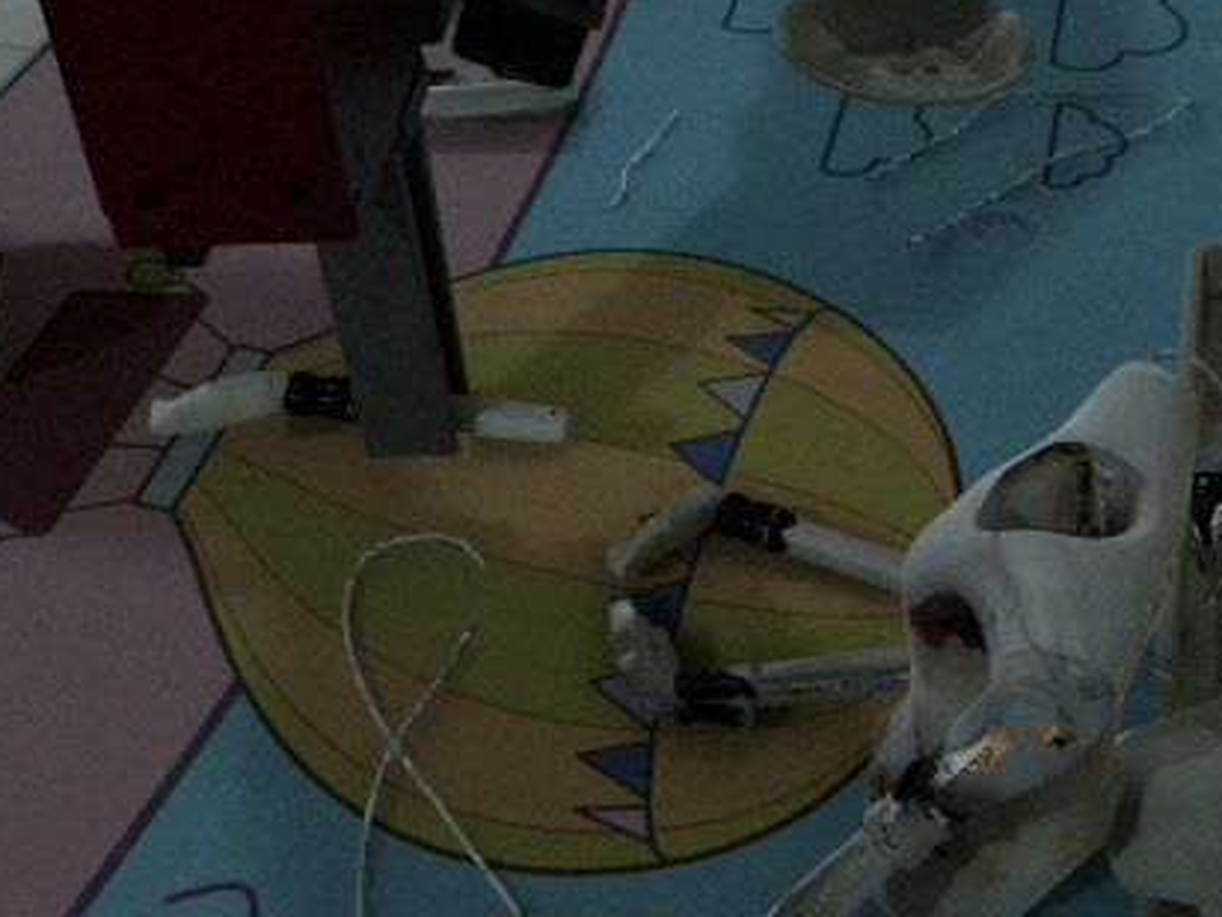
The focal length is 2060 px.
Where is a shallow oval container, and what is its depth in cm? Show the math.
Pixel: (820, 37)
Endpoints: (771, 23), (1034, 52)
Size in the image = √((1034 - 771)² + (52 - 23)²) = 265 px
True size ≈ 8.0 cm
Distance = focal length · true size / size in the image = 2060 · 8.0 / 265 = 62.2 cm
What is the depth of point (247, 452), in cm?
49.4
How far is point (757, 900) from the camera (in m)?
0.39
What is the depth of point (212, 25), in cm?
31.5
